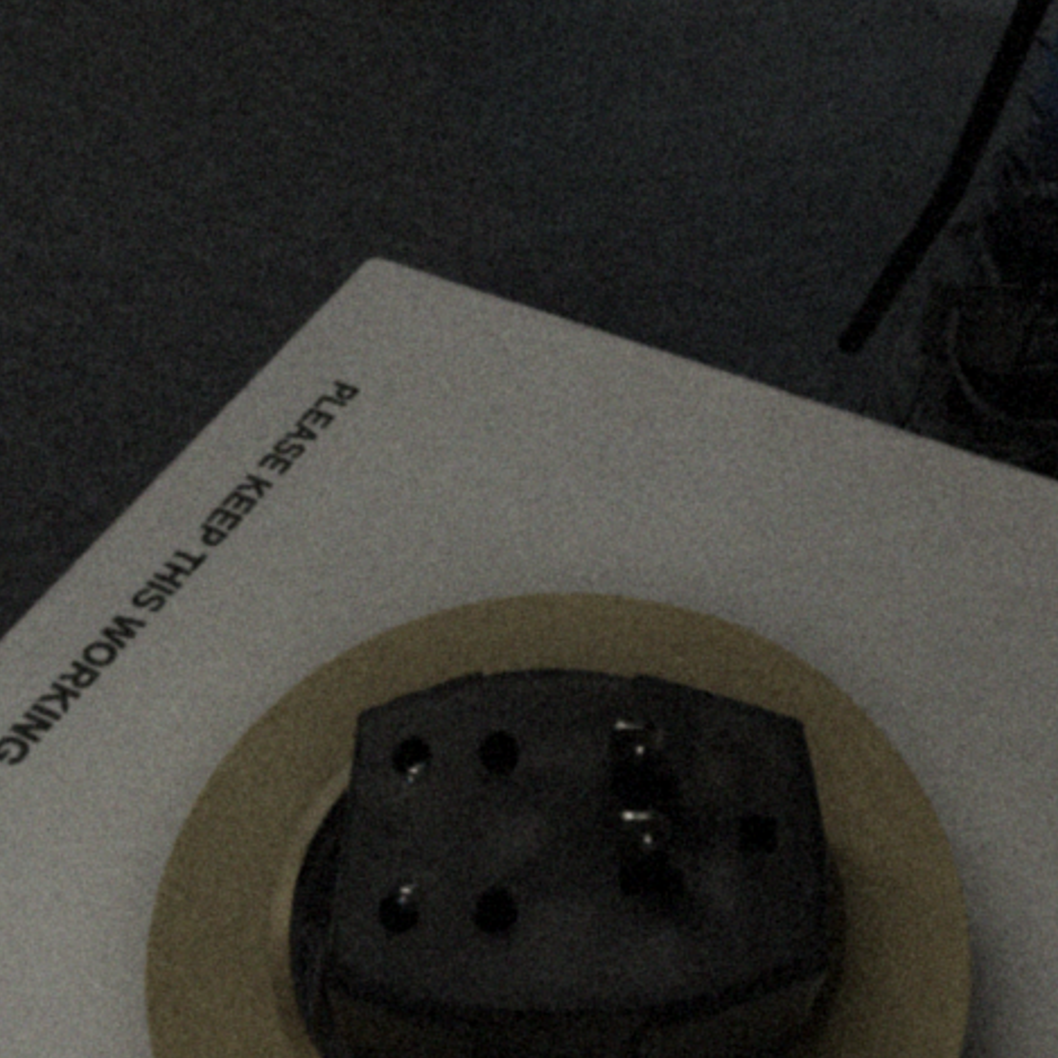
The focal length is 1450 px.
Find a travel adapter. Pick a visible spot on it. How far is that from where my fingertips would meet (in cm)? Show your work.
Where the fingertips would meet: pixel (500, 1048), depth ≈ 7.5 cm
Travel adapter: pixel (675, 903), depth ≈ 17.8 cm
Ahead = object depth - fingertip depth = 17.8 - 7.5 = 10.3 cm
Right of the fingertips ≈ 1.3 cm
Down from the fingertips ≈ 1.5 cm
Total distance = √(ahead² + right² + down²) = √(10.3² + 1.3² + 1.5²) = 10.5 cm
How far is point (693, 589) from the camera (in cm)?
27.5
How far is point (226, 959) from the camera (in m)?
0.201
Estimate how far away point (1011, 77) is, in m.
0.529
